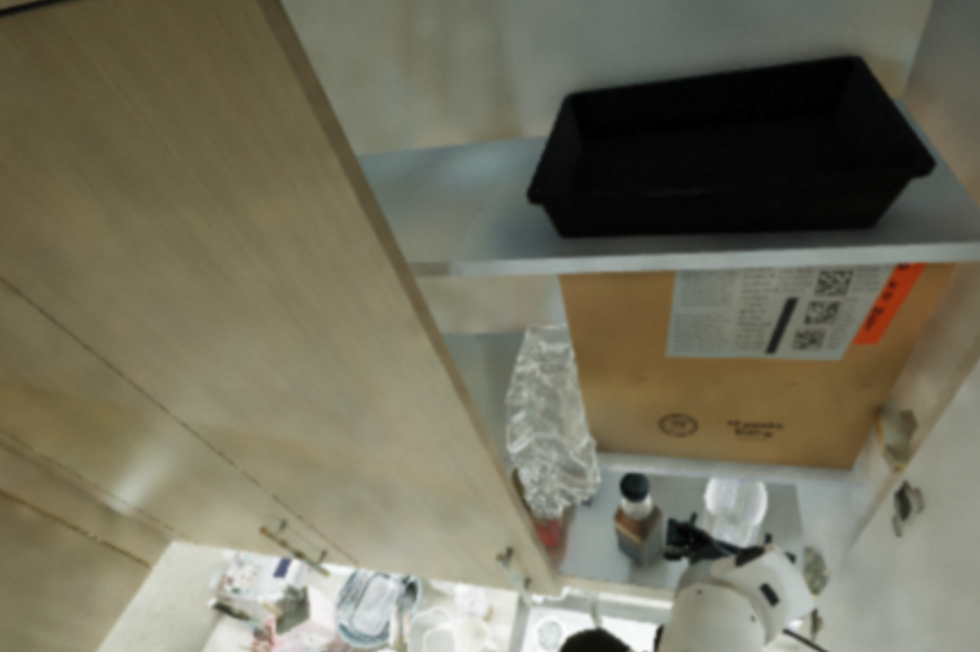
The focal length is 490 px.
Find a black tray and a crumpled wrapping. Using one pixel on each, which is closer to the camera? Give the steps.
Black tray: pixel (621, 182), depth ~ 44.6 cm
Crumpled wrapping: pixel (548, 424), depth ~ 54.4 cm
Comparison: 44.6 < 54.4
Answer: black tray
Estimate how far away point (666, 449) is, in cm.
59.1
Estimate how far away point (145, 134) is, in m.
0.30
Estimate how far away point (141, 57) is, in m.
0.26
